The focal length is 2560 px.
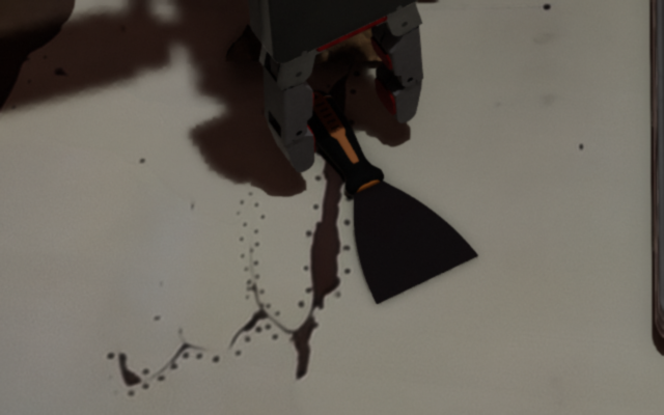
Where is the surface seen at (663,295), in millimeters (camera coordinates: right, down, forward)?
(272, 72, 2106)

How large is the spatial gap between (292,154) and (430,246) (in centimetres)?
14.5

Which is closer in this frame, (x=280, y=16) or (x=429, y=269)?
(x=280, y=16)

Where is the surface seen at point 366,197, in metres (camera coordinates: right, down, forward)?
(0.030, -0.009, 2.225)

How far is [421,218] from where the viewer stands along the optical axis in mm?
2216

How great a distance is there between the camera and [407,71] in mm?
2172

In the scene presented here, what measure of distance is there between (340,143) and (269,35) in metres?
0.223

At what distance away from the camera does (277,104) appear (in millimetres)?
2129

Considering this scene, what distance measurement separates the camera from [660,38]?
7.387 ft

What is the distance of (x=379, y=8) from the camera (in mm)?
2081

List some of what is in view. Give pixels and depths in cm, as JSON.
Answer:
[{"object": "black scraper spatula", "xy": [404, 238], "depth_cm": 220.6}]

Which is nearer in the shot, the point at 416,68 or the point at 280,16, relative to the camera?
the point at 280,16

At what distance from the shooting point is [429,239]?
2.206 m

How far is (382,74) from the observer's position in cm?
220.6

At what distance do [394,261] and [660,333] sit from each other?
0.236 metres

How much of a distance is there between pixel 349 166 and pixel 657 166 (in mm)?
266

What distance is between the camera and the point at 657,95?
223.2 cm
